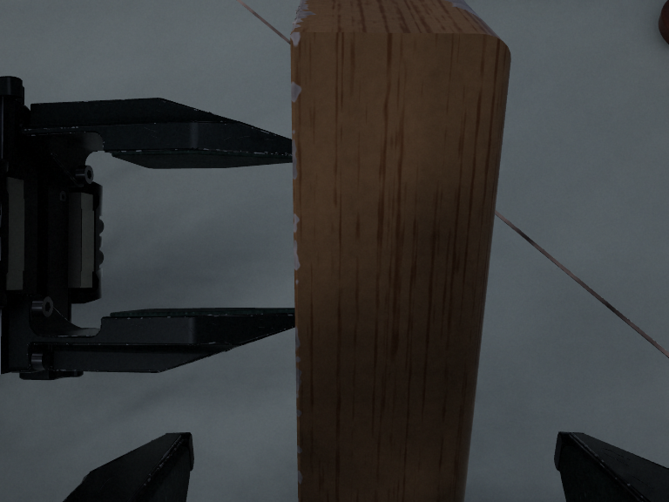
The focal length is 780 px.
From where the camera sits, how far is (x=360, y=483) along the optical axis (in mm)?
109

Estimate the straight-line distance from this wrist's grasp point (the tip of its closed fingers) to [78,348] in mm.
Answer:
123

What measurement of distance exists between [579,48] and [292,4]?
8.84 inches

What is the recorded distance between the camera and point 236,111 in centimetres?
52.7

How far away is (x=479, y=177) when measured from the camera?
9.0 cm

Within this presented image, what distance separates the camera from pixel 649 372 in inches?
14.69

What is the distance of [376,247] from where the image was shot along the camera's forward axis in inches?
3.68

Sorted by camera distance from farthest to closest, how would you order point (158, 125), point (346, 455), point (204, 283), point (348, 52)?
point (204, 283), point (158, 125), point (346, 455), point (348, 52)

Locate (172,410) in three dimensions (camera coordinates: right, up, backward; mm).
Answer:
(-75, -74, -364)

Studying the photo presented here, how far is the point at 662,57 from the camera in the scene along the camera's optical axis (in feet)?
1.836

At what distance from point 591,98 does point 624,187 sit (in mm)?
91

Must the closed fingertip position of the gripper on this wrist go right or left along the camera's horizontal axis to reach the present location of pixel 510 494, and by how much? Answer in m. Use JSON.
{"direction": "right", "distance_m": 0.069}

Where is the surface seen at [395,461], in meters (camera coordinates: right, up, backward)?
(0.008, -0.029, -0.108)

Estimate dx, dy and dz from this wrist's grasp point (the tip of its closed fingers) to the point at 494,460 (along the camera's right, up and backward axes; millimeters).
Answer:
(64, -64, -231)

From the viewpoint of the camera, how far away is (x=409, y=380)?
10.2 cm

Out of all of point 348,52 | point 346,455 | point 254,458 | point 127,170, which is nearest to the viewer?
point 348,52

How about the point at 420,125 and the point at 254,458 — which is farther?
the point at 254,458

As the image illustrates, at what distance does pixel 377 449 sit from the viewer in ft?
0.350

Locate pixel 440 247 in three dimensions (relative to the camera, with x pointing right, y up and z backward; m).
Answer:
(0.013, 0.000, -0.093)

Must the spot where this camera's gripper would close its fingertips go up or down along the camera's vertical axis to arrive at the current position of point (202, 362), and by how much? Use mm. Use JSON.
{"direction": "down", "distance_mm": 27}

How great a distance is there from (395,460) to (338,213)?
3.8 centimetres

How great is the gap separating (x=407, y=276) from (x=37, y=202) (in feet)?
0.548

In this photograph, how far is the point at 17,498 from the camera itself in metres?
0.336

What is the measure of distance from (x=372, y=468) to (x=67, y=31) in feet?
1.882

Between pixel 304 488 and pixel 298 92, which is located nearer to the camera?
pixel 298 92

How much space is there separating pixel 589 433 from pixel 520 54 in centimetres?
31.2

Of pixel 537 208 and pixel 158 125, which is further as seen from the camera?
pixel 537 208
